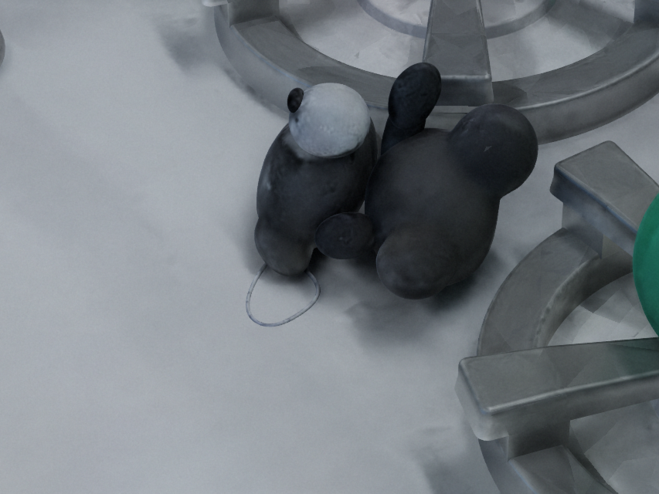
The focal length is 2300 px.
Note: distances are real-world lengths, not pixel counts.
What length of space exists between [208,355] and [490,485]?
7.4 centimetres

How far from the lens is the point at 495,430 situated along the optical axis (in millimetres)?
472

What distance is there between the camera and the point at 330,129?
0.520 meters

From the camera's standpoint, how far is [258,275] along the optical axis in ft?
1.773

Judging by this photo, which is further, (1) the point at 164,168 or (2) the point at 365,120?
(1) the point at 164,168

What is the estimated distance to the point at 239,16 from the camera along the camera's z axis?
1.960ft

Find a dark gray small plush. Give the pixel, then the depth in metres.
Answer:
[422,178], 0.519 metres

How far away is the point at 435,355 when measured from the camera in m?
0.520

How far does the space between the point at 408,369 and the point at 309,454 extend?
1.35 inches

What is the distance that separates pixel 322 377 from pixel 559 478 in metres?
0.067

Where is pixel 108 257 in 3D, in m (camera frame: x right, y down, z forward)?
(-0.053, 0.002, 0.547)

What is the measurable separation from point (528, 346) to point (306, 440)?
5.3 cm

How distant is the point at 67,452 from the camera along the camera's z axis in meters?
0.498

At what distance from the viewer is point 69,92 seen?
0.598 m

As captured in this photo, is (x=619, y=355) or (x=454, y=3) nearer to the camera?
(x=619, y=355)

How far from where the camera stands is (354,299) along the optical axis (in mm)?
535

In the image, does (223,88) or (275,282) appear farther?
(223,88)

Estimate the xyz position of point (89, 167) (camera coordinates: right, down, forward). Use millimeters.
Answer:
(-60, -20, 574)
